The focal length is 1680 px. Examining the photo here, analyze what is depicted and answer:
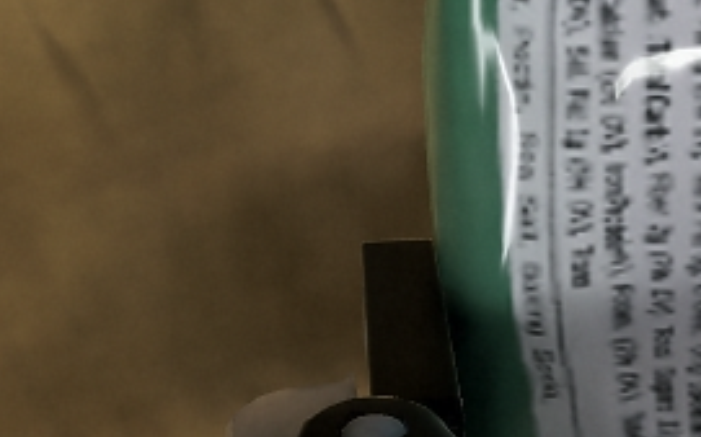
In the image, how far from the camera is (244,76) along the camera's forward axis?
0.670 feet

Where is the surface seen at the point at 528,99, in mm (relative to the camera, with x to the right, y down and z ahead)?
(15, -10, 139)

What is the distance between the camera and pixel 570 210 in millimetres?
140

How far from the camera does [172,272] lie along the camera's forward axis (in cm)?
21.3

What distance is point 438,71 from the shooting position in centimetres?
14.6

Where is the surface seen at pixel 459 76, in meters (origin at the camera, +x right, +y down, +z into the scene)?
(0.009, -0.012, 0.142)

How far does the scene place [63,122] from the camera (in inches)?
8.10

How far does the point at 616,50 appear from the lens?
135 mm

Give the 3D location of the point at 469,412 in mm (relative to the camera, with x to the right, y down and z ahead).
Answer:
(11, 18, 155)

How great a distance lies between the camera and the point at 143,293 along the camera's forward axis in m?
0.21

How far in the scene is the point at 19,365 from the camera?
217mm

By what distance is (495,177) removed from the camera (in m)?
0.14
